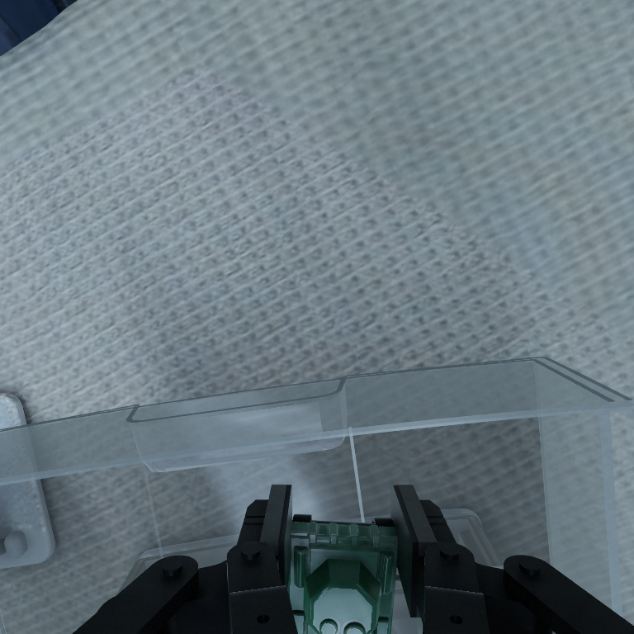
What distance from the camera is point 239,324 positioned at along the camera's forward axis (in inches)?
12.09

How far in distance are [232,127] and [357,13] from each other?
91mm

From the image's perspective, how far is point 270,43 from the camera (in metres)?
0.28

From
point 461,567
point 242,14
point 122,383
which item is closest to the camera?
point 461,567

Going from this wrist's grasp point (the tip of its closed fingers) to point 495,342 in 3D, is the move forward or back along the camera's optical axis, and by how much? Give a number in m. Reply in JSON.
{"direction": "forward", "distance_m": 0.136}

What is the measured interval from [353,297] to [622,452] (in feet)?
0.62

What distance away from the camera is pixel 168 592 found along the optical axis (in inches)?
4.62

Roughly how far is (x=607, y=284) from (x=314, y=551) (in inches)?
9.42

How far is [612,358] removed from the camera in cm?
30.9

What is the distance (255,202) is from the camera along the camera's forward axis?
29.8cm

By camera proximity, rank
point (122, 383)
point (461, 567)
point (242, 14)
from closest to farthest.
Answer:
point (461, 567), point (242, 14), point (122, 383)

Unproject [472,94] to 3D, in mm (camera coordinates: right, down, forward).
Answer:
(86, -123, 289)

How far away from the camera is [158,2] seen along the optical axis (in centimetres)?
28.3

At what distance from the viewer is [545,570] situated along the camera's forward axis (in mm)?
125

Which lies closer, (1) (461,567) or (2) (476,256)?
(1) (461,567)

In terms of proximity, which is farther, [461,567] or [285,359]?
[285,359]

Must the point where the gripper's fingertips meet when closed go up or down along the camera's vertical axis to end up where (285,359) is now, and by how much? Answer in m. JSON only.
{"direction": "up", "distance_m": 0.041}

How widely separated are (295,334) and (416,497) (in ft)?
0.52

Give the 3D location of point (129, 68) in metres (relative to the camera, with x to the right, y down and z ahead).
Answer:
(-0.104, -0.137, 0.289)

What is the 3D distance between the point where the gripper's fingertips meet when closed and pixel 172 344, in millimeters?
173

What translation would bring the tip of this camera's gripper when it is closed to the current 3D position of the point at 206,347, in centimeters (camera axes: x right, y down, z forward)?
(-7.3, -4.9, 13.7)

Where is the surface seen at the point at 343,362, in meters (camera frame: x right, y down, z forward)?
(0.016, 0.027, 0.311)

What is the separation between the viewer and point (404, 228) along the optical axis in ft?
0.98

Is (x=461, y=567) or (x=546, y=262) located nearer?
(x=461, y=567)

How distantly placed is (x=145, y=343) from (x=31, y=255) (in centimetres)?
8.3

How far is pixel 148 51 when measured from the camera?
0.942 feet
